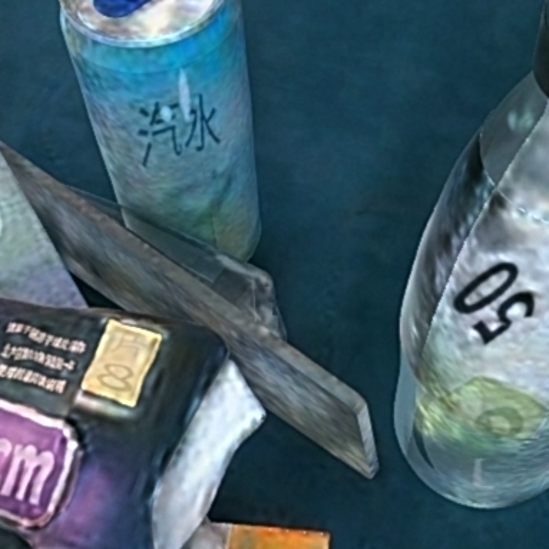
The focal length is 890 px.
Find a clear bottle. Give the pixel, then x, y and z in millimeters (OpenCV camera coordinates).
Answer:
[489, 333], at (54, 15, 225)

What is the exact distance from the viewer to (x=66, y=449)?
8.94 inches

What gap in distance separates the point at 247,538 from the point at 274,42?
0.929 feet

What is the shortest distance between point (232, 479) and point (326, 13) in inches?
10.08

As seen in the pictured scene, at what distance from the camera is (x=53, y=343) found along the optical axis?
0.243 metres

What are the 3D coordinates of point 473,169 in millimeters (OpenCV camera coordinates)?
(46, -24, 207)

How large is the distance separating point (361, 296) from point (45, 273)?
0.479ft

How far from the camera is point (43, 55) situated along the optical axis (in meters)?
0.462

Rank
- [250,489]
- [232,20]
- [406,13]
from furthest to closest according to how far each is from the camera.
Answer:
[406,13] → [250,489] → [232,20]

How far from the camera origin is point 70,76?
1.489 feet

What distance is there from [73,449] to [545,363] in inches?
4.80

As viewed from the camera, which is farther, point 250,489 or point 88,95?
point 250,489

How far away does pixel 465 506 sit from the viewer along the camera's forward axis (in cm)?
33.5

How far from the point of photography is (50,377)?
0.237 meters

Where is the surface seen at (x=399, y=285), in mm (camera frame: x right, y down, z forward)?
(54, 5, 385)

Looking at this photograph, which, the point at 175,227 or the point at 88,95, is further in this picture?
the point at 175,227

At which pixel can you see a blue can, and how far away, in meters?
[169, 52], 0.267 meters

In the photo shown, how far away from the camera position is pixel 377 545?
1.077 ft

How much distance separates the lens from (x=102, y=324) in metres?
0.246
